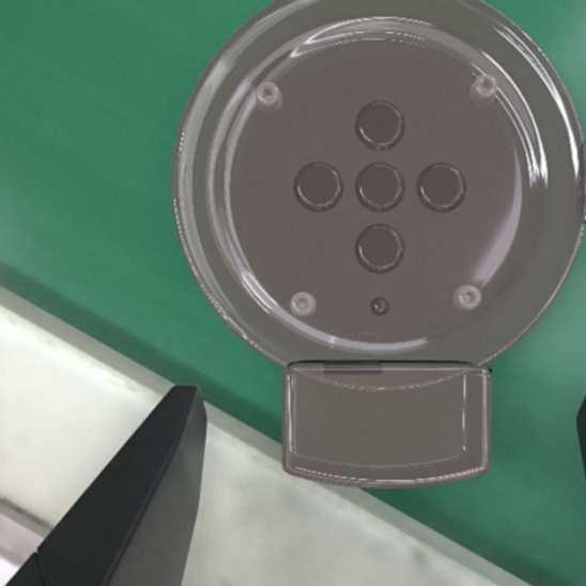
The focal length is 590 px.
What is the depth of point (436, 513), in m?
0.138
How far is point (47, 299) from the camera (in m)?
0.136
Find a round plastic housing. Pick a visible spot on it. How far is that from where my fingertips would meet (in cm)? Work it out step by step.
Where the fingertips would meet: at (392, 403), depth ≈ 10.3 cm
Round plastic housing: at (410, 138), depth ≈ 13.2 cm
Ahead = object depth − fingertip depth = 13.2 − 10.3 = 2.9 cm
Right of the fingertips ≈ 0.6 cm
Down from the fingertips ≈ -5.6 cm
Distance = √(ahead² + right² + down²) = √(2.9² + 0.6² + (-5.6)²) = 6.3 cm
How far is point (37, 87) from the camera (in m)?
0.136
